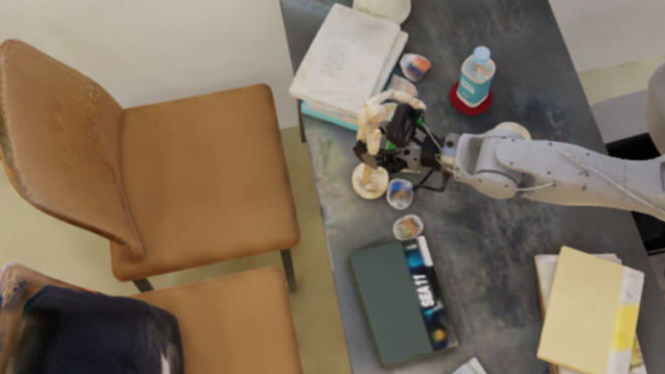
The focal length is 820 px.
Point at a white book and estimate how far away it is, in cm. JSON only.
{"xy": [353, 40], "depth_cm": 171.7}
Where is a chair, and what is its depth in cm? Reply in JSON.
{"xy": [72, 156], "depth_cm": 176.2}
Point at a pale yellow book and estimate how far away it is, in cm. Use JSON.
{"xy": [579, 285], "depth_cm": 146.8}
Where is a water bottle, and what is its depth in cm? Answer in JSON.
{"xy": [472, 90], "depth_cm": 166.8}
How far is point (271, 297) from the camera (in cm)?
183.9
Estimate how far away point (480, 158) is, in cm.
137.8
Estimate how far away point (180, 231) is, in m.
1.92
